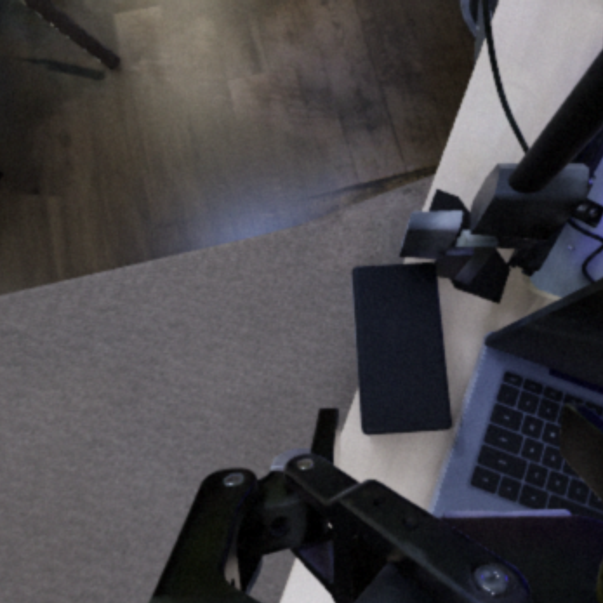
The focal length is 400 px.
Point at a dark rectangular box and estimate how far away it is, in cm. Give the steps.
Position in the image: (407, 337)
Edge pixels: (395, 264), (406, 432)
Apparent size = √((406 − 395)² + (432 − 264)²) = 168 px
True size ≈ 14.2 cm
Distance from the camera = focal length × true size ÷ apparent size = 400 × 14.2 ÷ 168 = 33.8 cm
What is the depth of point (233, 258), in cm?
116.3
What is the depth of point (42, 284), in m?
1.135
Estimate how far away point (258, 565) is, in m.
0.105
